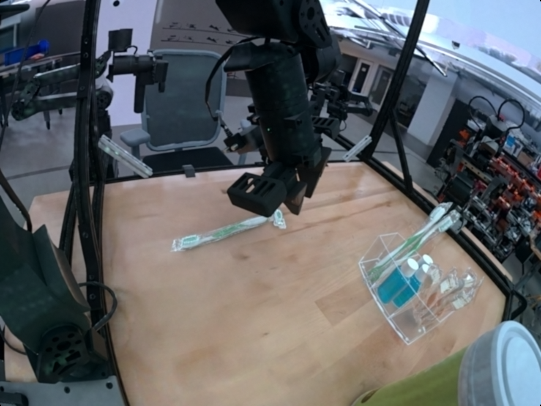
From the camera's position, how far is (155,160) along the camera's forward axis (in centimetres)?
112.5

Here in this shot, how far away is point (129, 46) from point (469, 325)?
1.011 metres

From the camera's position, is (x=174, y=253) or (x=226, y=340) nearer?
(x=226, y=340)

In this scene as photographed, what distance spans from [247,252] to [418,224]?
1.667 feet

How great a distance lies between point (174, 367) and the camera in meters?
0.204

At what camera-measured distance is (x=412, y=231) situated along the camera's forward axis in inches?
21.36

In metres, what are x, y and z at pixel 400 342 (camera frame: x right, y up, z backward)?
(0.207, -0.222, -0.283)

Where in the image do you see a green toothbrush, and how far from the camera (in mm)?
(203, 240), 351 mm

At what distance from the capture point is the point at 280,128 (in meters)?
0.219

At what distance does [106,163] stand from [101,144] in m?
0.116

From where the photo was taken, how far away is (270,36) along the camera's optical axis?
0.156 m

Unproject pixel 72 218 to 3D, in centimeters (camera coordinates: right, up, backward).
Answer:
(-33.9, -2.7, -29.5)

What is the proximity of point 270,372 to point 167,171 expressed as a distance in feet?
1.476

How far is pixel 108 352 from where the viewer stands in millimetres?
174

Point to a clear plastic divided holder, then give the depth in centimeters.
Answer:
(386,270), 32.7 centimeters

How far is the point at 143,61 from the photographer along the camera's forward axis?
0.468 metres

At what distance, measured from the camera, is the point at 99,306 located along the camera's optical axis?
20.7 cm

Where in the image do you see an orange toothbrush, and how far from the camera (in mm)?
(429, 286), 211 mm

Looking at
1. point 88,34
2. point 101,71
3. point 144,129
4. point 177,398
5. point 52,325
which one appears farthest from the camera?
point 144,129

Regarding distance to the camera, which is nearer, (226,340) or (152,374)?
(152,374)
